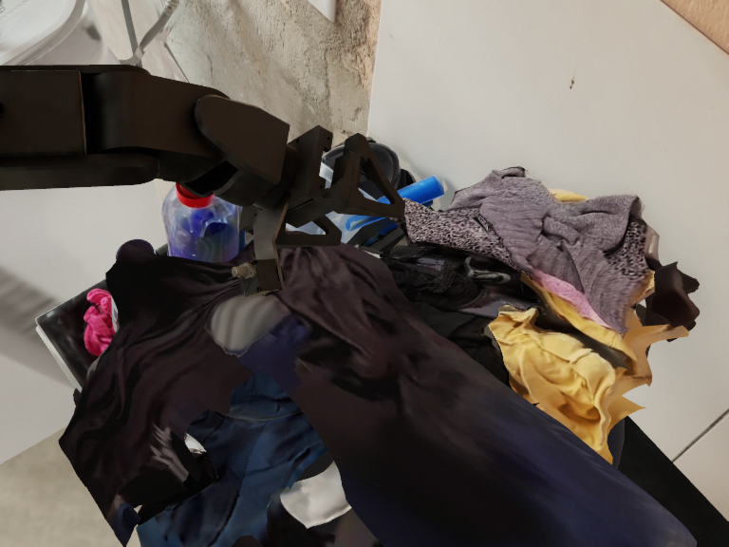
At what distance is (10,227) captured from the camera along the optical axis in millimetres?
1364

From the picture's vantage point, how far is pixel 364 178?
3.845ft

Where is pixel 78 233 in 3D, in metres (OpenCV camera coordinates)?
(-0.476, -0.067, 1.467)

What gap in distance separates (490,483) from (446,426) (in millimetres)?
65

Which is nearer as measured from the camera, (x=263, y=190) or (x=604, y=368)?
(x=263, y=190)

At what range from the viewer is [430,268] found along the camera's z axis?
901 millimetres

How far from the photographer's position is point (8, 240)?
4.532ft

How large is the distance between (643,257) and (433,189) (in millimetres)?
337

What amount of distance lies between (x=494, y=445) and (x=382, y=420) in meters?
0.101

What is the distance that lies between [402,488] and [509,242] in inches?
10.47

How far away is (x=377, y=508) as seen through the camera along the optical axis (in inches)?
30.46

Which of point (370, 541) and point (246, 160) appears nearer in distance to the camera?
point (246, 160)

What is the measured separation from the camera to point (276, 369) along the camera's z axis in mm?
794

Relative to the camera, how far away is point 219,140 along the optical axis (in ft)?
2.133

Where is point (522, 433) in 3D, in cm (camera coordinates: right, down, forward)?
(14.0, 14.1, 77.9)

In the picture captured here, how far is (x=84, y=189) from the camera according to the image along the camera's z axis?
139.9 centimetres

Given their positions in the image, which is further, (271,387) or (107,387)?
(107,387)
